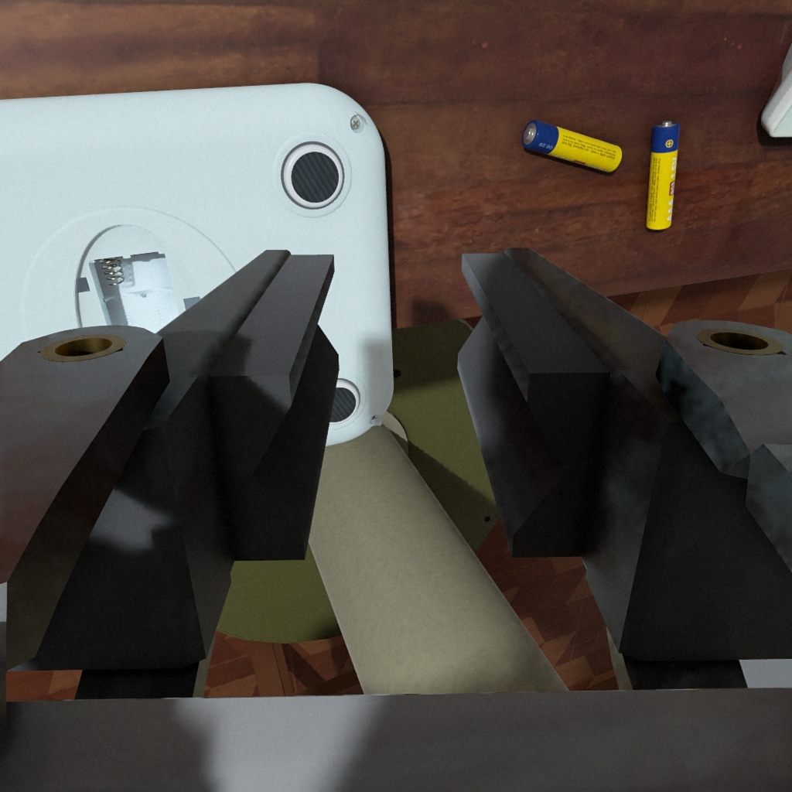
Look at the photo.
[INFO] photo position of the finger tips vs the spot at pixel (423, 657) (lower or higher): higher
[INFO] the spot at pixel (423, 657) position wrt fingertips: right by 3cm, down by 36cm, forward by 24cm
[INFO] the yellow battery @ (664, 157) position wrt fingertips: right by 11cm, up by 2cm, forward by 16cm
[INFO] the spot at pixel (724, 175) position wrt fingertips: right by 15cm, up by 1cm, forward by 19cm
